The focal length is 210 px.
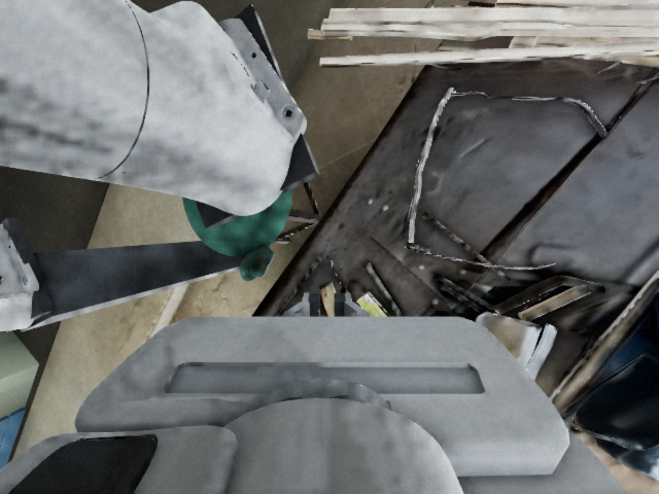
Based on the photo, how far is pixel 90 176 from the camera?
12.5 cm

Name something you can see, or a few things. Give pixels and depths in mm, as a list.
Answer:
- thin dark rod (425, 215): 207 mm

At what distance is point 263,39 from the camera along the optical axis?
230mm

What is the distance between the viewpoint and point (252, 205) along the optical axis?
0.240 meters

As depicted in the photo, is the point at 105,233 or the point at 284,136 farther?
the point at 105,233

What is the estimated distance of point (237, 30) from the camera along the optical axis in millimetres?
234

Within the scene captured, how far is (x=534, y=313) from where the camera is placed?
0.184m

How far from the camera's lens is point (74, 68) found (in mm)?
86

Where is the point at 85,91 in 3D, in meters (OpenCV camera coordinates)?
(-0.108, -0.069, 0.092)

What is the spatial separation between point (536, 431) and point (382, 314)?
0.508 ft

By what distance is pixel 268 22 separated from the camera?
957 mm

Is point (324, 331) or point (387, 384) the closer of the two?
point (387, 384)

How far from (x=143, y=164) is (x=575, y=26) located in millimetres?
294

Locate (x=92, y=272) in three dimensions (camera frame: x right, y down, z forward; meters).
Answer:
(-0.581, 0.062, 0.503)

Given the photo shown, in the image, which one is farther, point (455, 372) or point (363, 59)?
point (363, 59)

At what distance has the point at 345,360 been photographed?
0.336ft

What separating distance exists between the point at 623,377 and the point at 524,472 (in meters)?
0.216

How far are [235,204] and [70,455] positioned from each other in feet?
0.668
